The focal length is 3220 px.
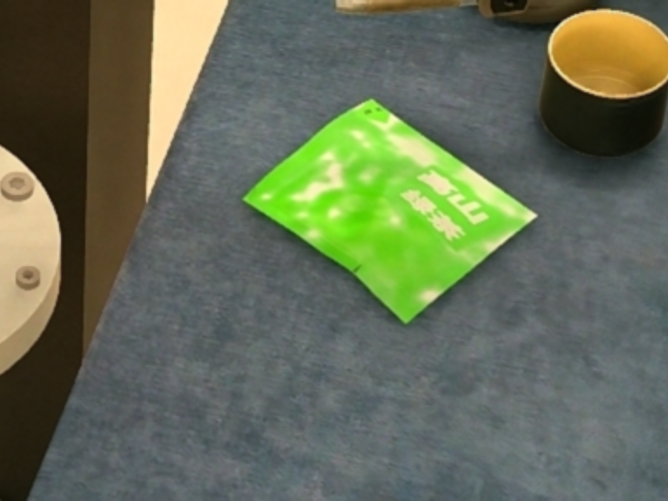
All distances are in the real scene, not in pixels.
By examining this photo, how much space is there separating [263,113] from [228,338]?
13.8cm

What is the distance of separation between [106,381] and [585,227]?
0.230m

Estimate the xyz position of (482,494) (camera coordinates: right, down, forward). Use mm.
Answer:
(60, 99, 1307)

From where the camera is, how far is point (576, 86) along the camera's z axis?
4.654 feet

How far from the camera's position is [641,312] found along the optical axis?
1384 millimetres

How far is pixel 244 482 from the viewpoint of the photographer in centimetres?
130.3

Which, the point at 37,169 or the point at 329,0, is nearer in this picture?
the point at 329,0

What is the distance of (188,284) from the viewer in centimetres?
137.6

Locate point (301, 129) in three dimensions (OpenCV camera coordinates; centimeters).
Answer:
(-1.4, -5.4, 144.7)

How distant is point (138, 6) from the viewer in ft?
6.302

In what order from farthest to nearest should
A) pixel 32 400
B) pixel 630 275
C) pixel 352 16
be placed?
1. pixel 32 400
2. pixel 352 16
3. pixel 630 275

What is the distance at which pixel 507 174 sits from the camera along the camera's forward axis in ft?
4.712

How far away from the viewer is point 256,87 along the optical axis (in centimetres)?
146.4

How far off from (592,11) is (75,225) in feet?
1.787

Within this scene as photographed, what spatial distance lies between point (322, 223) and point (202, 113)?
8.8cm

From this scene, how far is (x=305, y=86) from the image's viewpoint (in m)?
1.467

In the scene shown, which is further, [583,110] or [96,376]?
[583,110]
